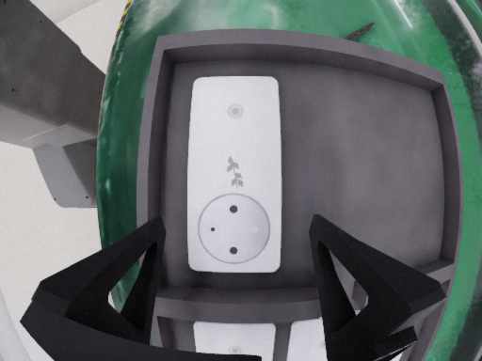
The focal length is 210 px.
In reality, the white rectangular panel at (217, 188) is 3 inches wide.
